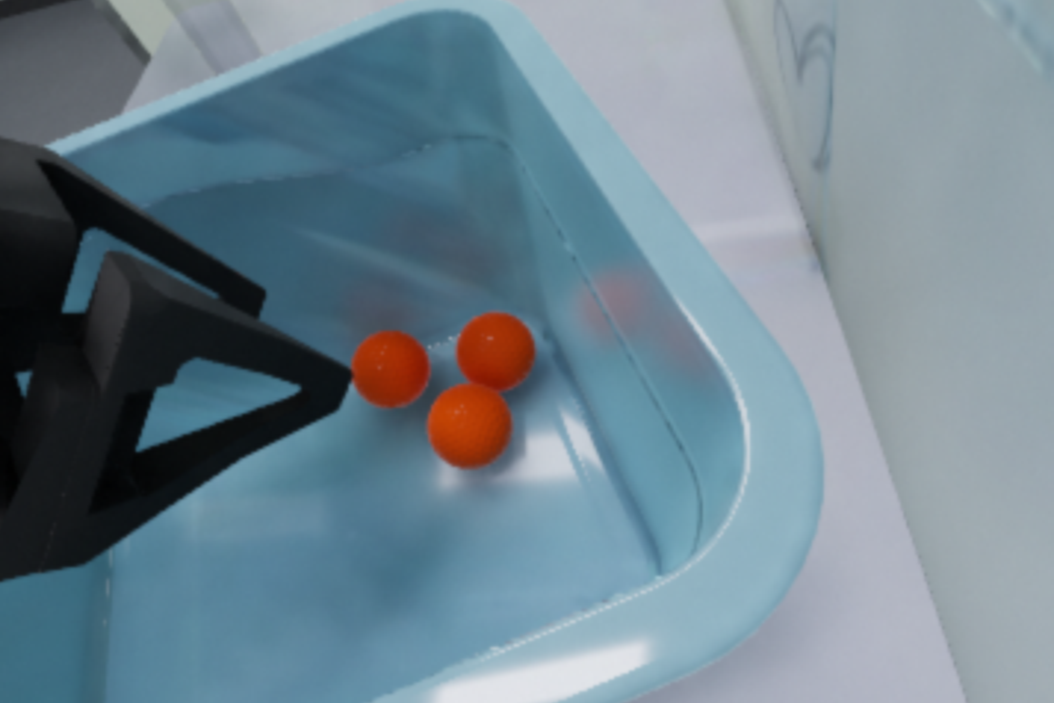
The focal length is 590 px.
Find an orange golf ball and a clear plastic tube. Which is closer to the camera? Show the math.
Orange golf ball: at (459, 438), depth ~ 27.5 cm
Clear plastic tube: at (225, 51), depth ~ 47.8 cm
Depths: 27.5 < 47.8
Closer: orange golf ball
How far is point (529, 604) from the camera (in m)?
0.266
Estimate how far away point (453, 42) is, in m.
0.223
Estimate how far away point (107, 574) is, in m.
0.317
